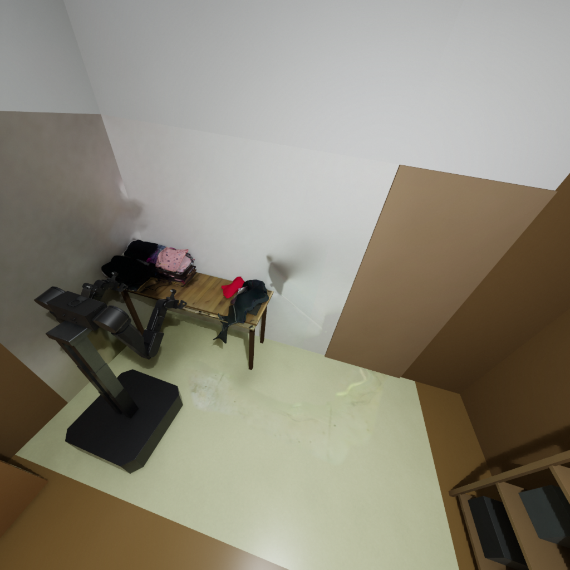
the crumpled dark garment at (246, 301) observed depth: 1.94 m.
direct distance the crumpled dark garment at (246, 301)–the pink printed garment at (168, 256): 0.91 m.
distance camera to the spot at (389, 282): 1.89 m.
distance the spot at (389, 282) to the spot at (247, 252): 1.31 m.
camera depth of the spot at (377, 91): 1.24 m.
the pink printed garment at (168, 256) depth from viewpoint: 2.12 m.
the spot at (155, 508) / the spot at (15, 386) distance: 1.34 m.
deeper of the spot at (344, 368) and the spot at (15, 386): The spot at (344, 368).
